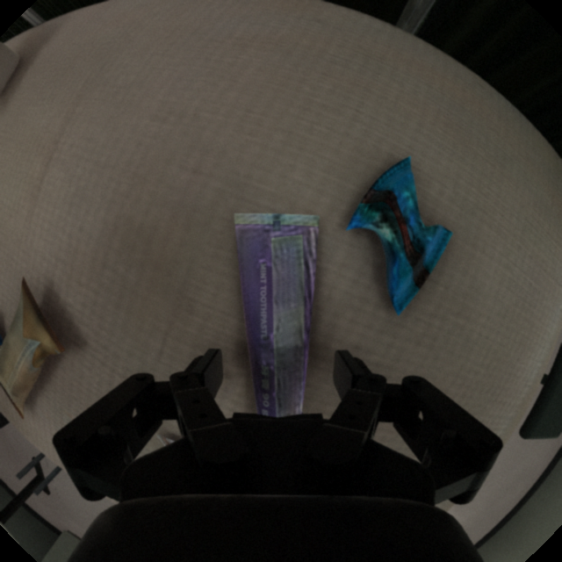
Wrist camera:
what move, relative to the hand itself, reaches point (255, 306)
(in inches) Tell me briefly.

Should be 0.5 inches left, 1.4 inches up and 0.2 inches forward.

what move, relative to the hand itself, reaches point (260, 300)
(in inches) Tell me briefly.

Should be 0.4 inches left, 1.5 inches up and 0.2 inches forward.

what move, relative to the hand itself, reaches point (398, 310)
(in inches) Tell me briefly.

Should be 3.1 inches right, 1.2 inches up and 0.5 inches forward.

